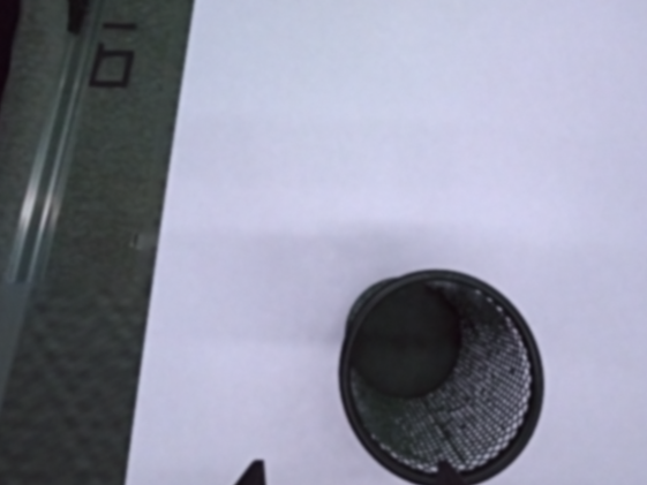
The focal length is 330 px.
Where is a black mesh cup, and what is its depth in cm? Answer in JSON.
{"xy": [413, 358], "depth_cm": 23.6}
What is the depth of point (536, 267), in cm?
25.1
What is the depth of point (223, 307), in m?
0.24
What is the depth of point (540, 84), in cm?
27.8
